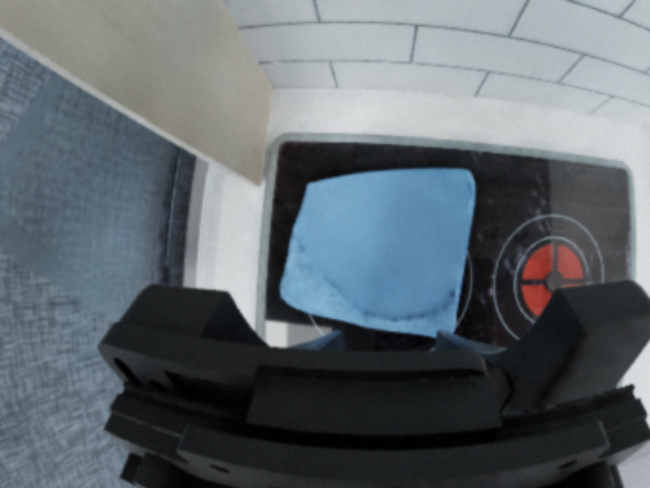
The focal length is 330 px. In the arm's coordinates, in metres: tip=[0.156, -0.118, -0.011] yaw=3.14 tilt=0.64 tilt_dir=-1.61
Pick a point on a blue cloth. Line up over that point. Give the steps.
Blue cloth: at (403, 231)
Going straight down, the gripper lands at: (388, 323)
Offset right in the image: about 0.009 m
Offset up in the image: about 0.055 m
Image right, in the arm's axes = (cos(yaw), sin(yaw)) = (cos(3.14), sin(3.14)) = (-1.000, 0.002)
Image up, in the arm's axes = (-sin(yaw), cos(yaw)) = (-0.002, -1.000)
Move = offset right * image right + offset up * image up = 0.009 * (-1.000, 0.002) + 0.055 * (-0.002, -1.000) = (-0.009, -0.055) m
New position = tip + move = (0.156, -0.118) + (-0.009, -0.055) = (0.147, -0.173) m
Length of the move = sqrt((-0.009)^2 + (-0.055)^2) = 0.056 m
Lined up before moving (within 0.02 m)? 0.056 >= 0.02, so no
